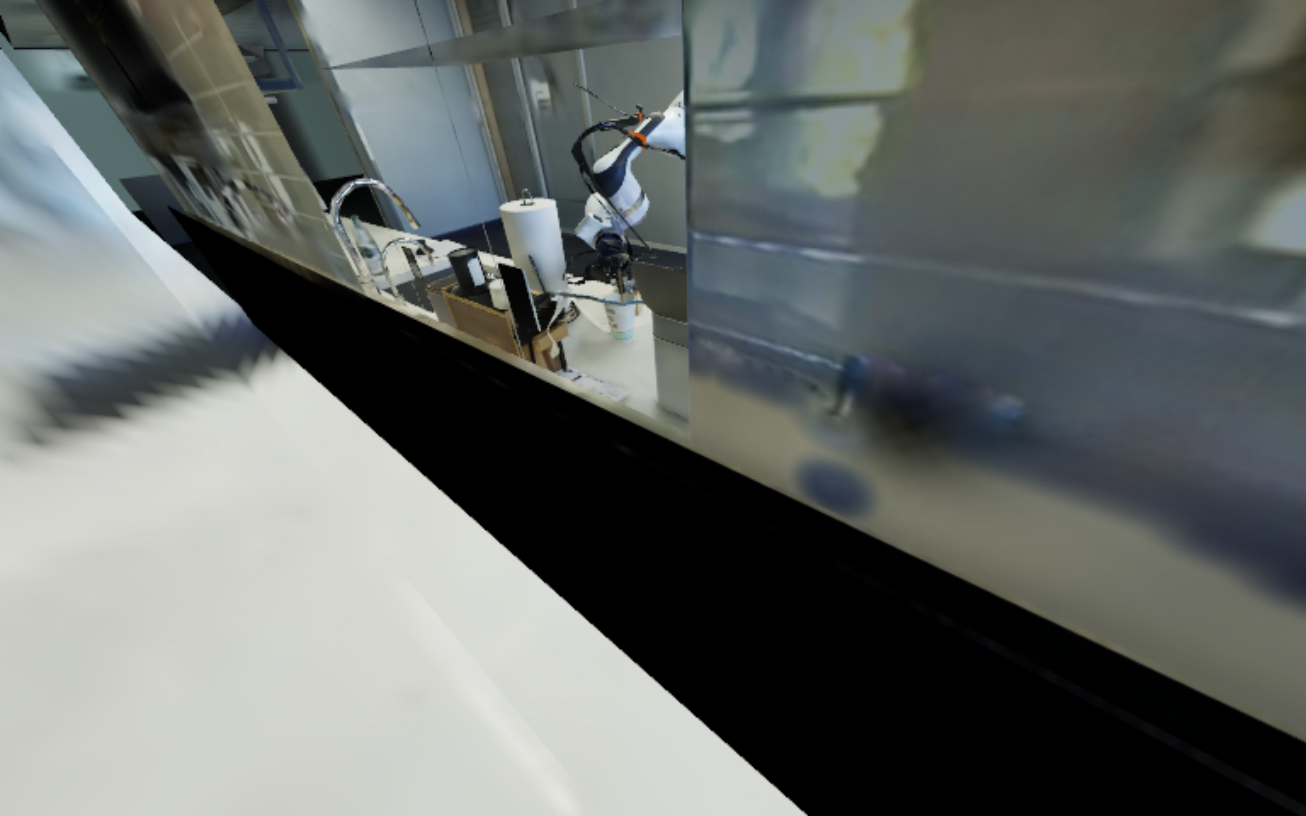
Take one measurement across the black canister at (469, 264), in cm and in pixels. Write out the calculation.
Real span ≈ 11.2 cm
Edges: (468, 246), (473, 295)
Span in pixels = √((473 − 468)² + (295 − 246)²) = 49 px
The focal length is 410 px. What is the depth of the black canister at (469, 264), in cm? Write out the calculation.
Distance = focal length × real span / span in pixels = 410 × 11.2 / 49 = 93.7 cm
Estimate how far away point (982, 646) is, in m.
0.385
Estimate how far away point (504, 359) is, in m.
0.865
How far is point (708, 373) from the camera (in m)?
0.517
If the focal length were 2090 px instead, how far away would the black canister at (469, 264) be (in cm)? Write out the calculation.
Distance = focal length × real span / span in pixels = 2090 × 11.2 / 49 = 477.7 cm
